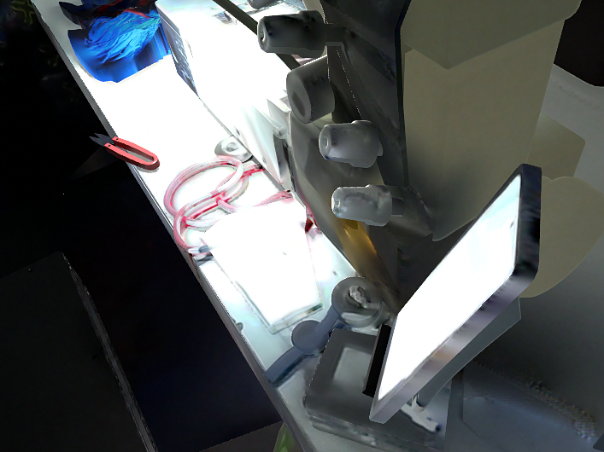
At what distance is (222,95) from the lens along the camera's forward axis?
566 millimetres

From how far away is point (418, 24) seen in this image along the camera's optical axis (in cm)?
28.8

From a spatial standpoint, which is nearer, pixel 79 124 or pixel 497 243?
pixel 497 243

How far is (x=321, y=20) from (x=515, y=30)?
10.2cm

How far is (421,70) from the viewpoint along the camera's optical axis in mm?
306

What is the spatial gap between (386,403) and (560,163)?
22.6cm

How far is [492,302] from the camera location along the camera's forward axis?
25.1cm

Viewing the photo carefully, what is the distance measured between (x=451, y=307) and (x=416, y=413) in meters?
0.131

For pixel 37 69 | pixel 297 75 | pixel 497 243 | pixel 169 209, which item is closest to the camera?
pixel 497 243

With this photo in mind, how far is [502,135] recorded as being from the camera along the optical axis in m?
0.347

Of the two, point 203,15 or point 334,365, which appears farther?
point 203,15

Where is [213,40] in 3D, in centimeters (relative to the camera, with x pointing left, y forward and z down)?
(9.0, 57.2, -18.8)

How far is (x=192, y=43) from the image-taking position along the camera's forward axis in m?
0.574

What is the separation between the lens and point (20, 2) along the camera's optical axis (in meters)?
1.277

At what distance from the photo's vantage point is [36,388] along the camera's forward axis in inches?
33.97

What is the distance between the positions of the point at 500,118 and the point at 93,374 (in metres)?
0.751

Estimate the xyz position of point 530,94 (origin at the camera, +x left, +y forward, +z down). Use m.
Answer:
(-0.137, 0.336, -0.079)
